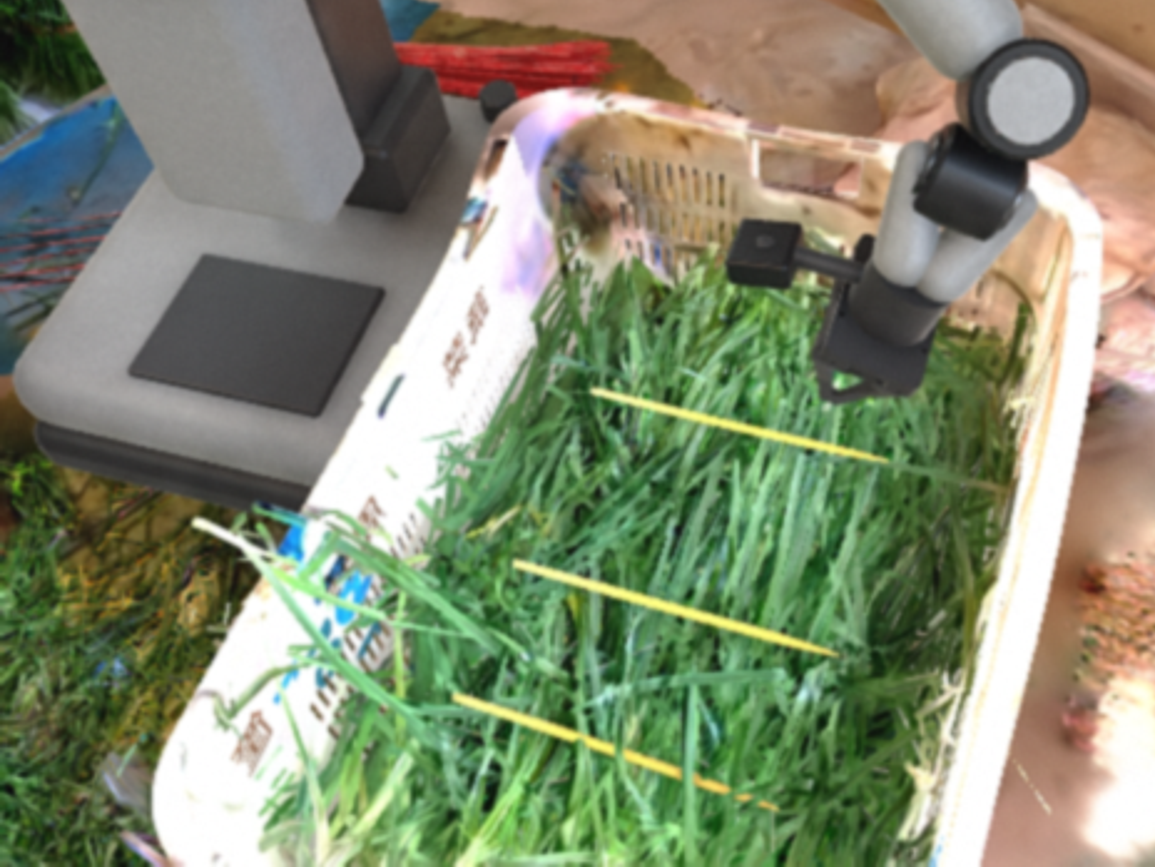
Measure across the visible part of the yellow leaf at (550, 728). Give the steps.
Real size ≈ 12.0 cm
Endpoints: (454, 695), (614, 750)
Apparent size = √((614 − 454)² + (750 − 695)²) = 169 px
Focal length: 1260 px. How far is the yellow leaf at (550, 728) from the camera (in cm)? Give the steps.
Depth = focal length × real size ÷ apparent size = 1260 × 12.0 ÷ 169 = 89.5 cm
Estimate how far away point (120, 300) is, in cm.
121.8
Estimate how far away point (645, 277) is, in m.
1.169
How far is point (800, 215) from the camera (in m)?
1.082
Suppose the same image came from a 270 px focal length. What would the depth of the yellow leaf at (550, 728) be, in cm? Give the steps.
Depth = focal length × real size ÷ apparent size = 270 × 12.0 ÷ 169 = 19.2 cm
